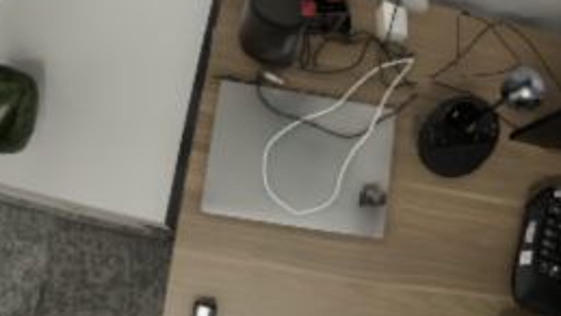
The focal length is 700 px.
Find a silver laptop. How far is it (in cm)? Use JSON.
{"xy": [299, 150], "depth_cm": 115.1}
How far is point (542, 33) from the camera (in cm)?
131.8
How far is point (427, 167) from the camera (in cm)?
116.9
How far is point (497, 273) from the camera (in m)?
1.183
